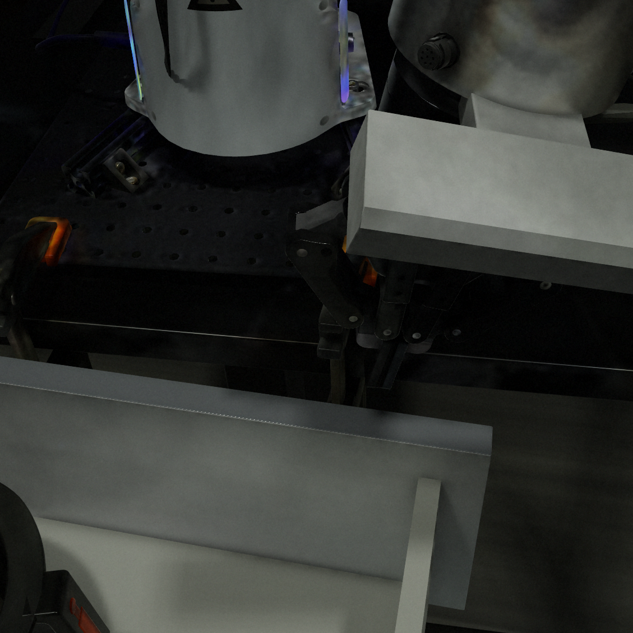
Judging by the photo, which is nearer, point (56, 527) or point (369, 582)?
point (369, 582)

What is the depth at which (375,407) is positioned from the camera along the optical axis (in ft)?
4.711

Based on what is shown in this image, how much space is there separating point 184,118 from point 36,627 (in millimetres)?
338

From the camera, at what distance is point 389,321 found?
0.379 m

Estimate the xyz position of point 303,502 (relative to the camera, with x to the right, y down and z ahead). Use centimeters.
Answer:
(-0.8, 10.8, 48.2)

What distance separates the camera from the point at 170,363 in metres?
1.535

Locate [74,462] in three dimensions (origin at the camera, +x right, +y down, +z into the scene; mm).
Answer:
(-147, 89, 507)

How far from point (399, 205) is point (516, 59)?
2.74 inches

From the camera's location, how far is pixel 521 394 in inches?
56.64

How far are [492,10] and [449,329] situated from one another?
0.168m

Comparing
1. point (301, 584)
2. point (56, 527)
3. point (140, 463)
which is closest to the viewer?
point (140, 463)

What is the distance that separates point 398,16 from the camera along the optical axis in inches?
11.04

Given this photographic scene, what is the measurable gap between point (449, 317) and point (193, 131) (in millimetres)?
260

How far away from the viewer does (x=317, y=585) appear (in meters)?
0.523

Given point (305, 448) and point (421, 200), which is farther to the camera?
point (305, 448)

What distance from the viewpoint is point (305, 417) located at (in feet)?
1.434

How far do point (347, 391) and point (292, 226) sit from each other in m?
0.190

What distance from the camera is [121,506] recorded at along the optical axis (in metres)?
0.532

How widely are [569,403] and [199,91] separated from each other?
105.9 centimetres

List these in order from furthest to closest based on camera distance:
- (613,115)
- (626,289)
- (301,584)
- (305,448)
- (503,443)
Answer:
(503,443) → (301,584) → (305,448) → (613,115) → (626,289)

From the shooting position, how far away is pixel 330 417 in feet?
1.432

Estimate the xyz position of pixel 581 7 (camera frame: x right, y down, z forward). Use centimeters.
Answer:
(7.8, -9.2, 24.2)

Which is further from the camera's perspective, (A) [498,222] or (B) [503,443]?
(B) [503,443]
